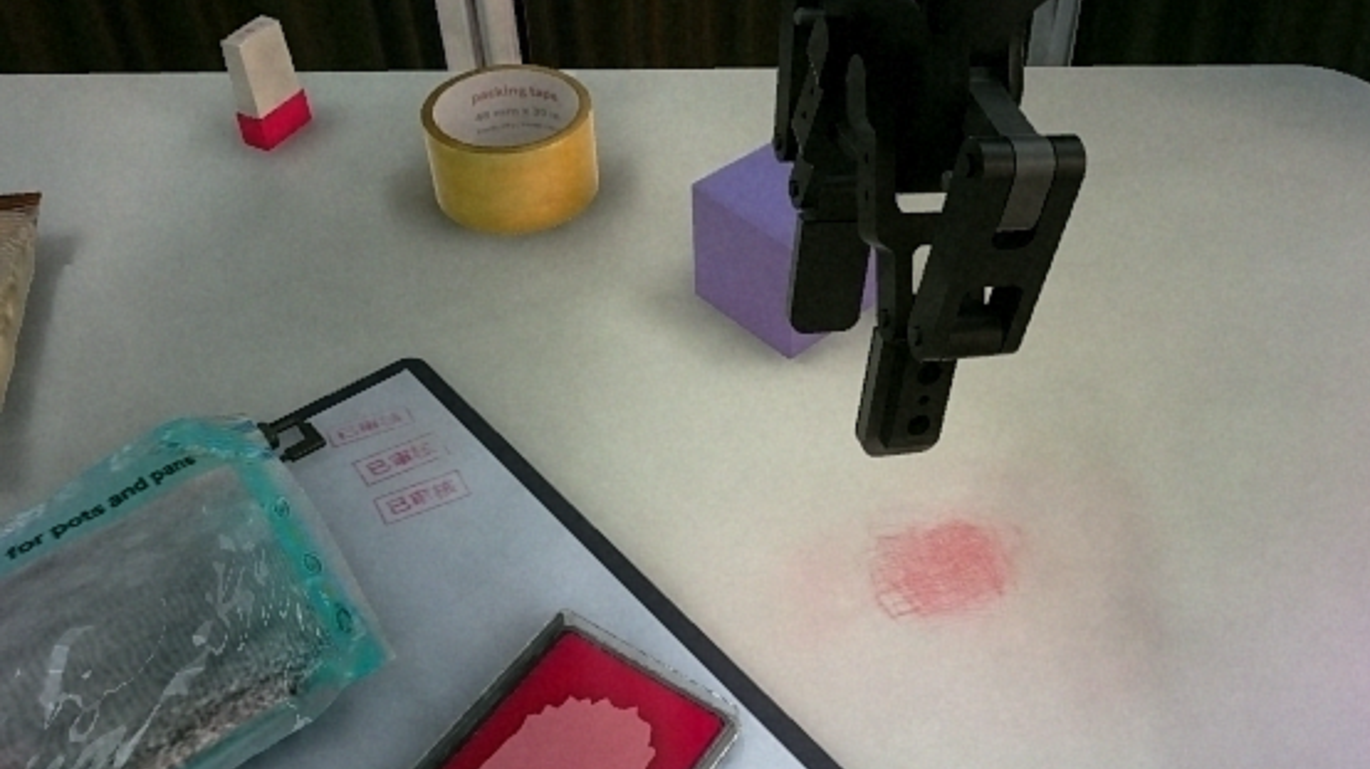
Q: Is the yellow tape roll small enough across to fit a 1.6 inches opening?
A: no
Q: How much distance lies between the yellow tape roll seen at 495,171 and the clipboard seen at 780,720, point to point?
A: 12.6 inches or so.
